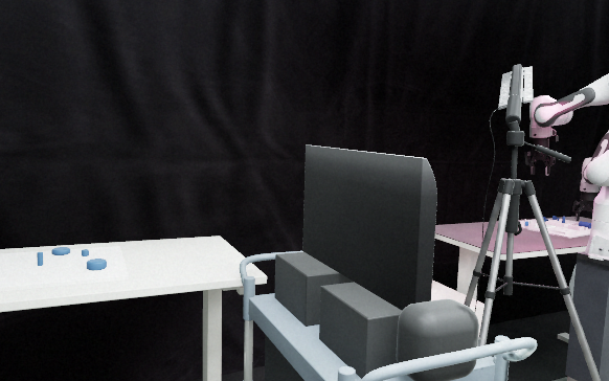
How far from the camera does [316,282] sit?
124.5 centimetres

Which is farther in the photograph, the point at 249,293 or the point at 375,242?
the point at 249,293

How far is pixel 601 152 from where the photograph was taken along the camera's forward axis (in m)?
2.341

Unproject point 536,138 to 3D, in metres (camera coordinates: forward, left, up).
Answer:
(2.150, -1.012, 0.226)

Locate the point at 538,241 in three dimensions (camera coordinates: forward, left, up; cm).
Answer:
(222.8, -106.0, -23.1)

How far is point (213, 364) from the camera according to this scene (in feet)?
5.920

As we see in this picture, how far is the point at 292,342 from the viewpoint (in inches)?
45.59

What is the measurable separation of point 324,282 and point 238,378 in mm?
1448

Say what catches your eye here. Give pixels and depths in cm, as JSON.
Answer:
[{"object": "tripod stand", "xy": [508, 216], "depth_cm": 155.7}, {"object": "table", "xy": [222, 261], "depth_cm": 171.5}]

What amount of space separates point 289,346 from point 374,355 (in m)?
0.258

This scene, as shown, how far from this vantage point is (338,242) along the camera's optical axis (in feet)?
4.132

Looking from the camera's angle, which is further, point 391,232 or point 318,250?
point 318,250

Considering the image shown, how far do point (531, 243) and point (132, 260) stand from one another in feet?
5.364

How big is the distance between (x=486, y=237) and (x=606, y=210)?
588 millimetres

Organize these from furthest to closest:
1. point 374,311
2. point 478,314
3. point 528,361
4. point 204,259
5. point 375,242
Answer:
point 528,361 > point 478,314 > point 204,259 > point 375,242 > point 374,311

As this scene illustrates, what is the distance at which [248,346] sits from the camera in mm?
1483

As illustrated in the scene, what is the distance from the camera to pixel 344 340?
3.444ft

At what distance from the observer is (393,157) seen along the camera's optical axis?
101.7cm
